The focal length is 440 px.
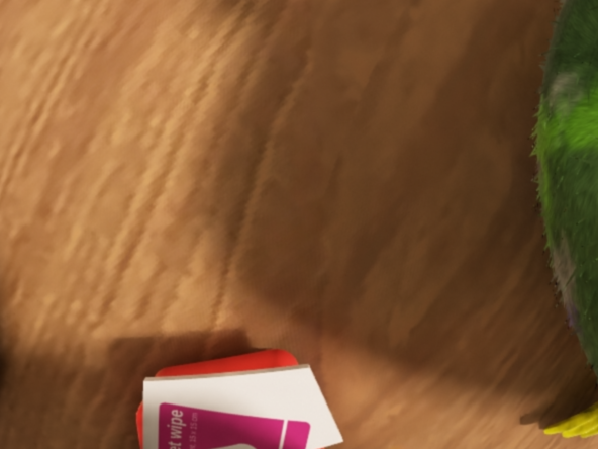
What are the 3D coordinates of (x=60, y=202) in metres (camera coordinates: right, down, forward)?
(-0.051, -0.004, 0.084)

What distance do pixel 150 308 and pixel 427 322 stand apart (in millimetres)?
60

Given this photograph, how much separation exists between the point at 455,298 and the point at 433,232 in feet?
0.05

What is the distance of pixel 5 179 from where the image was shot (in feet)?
0.27

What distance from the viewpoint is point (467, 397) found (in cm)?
9.8

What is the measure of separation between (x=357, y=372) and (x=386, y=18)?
0.08 meters

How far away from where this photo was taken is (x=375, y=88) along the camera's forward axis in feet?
0.28

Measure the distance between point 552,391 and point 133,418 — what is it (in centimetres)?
10.8

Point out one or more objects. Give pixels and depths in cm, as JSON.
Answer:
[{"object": "pink wipe sachet", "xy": [262, 410], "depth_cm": 7.4}]

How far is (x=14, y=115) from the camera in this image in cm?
8.0

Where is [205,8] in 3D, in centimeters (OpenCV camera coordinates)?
(-1.8, -4.3, 7.9)

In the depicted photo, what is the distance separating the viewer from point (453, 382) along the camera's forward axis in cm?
9.6

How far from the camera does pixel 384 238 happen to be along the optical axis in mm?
89

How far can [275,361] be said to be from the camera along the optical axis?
86 millimetres

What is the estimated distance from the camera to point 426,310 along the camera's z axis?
93mm
